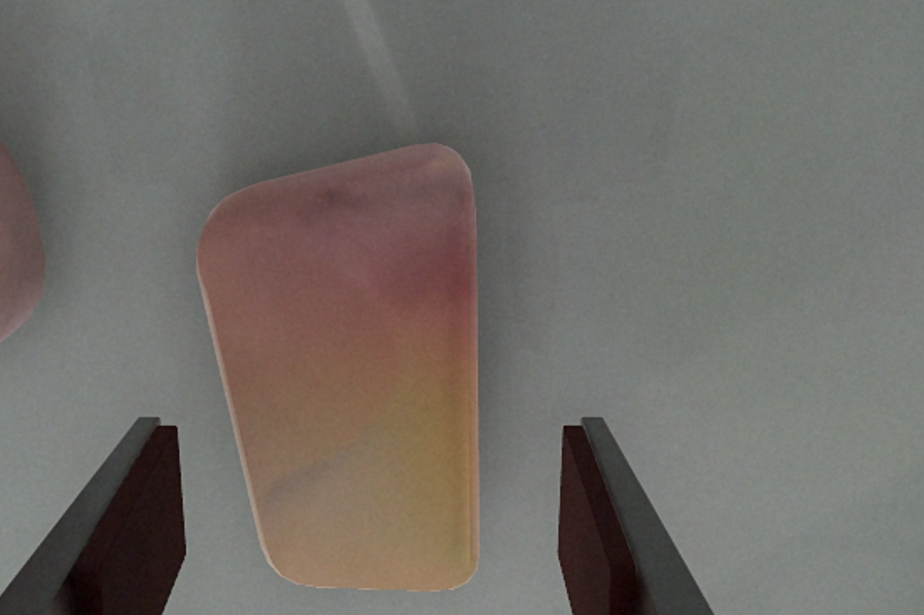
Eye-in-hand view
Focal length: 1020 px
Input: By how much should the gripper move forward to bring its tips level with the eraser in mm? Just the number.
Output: 7
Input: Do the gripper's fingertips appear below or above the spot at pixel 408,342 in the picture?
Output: below
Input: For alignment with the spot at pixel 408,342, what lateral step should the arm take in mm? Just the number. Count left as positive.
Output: -6
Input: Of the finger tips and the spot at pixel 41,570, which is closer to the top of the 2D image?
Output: the finger tips
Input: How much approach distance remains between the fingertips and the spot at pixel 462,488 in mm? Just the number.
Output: 9
